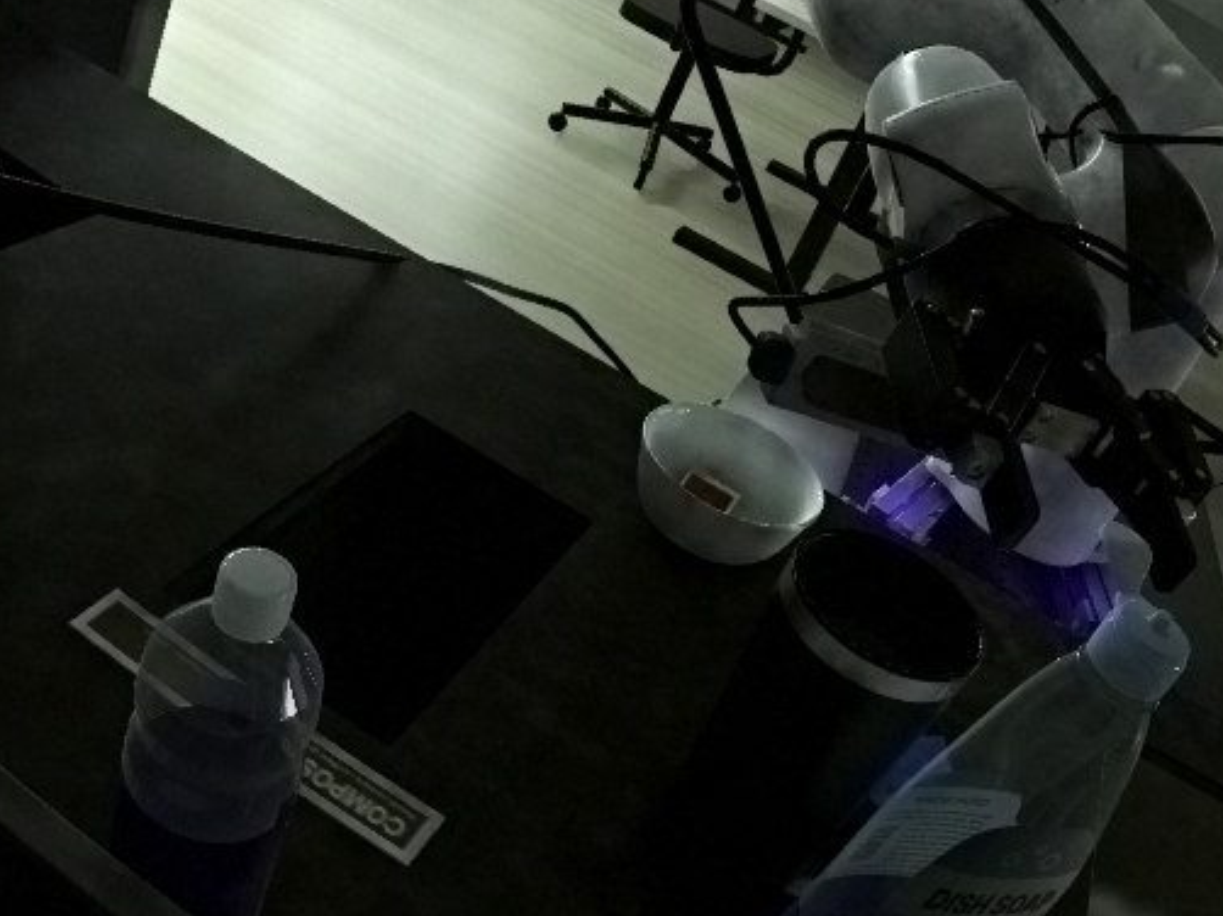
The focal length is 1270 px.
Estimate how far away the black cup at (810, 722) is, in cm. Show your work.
Physical size ≈ 7.7 cm
Opposite edges: (726, 680), (893, 765)
Size in pixels = √((893 − 726)² + (765 − 680)²) = 187 px
Depth = focal length × physical size / size in pixels = 1270 × 7.7 / 187 = 52.3 cm
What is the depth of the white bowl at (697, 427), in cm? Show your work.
Physical size ≈ 10.7 cm
Opposite edges: (640, 445), (806, 528)
Size in pixels = √((806 − 640)² + (528 − 445)²) = 186 px
Depth = focal length × physical size / size in pixels = 1270 × 10.7 / 186 = 73.1 cm
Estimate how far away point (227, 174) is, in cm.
90.1
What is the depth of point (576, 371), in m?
0.88
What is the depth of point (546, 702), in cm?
59.8
